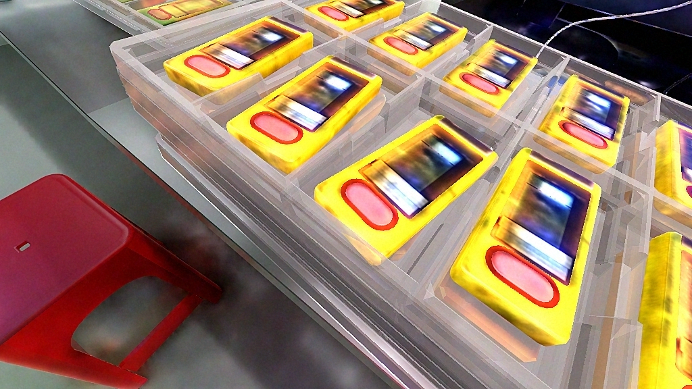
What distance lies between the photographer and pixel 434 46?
28.4 centimetres

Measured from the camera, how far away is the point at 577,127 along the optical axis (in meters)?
0.227

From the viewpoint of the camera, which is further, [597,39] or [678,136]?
[597,39]

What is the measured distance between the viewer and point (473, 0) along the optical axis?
1.848 ft

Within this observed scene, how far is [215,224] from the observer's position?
247mm

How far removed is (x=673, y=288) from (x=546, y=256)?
7.2 cm

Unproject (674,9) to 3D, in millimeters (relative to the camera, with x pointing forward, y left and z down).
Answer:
(365, -449, -253)

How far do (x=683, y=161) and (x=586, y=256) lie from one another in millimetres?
164

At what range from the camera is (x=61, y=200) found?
1.886 feet

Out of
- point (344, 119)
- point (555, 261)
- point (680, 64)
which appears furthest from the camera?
point (680, 64)

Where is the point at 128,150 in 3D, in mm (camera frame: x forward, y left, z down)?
(283, 230, -47)

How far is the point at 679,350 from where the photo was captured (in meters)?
0.129

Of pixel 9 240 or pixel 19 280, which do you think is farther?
pixel 9 240

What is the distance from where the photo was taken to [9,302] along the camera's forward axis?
0.458 meters

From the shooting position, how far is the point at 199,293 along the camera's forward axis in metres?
0.832

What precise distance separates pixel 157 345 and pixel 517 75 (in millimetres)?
1039

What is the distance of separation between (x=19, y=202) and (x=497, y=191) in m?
0.875

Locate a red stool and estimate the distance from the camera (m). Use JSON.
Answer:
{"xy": [46, 311], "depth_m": 0.469}
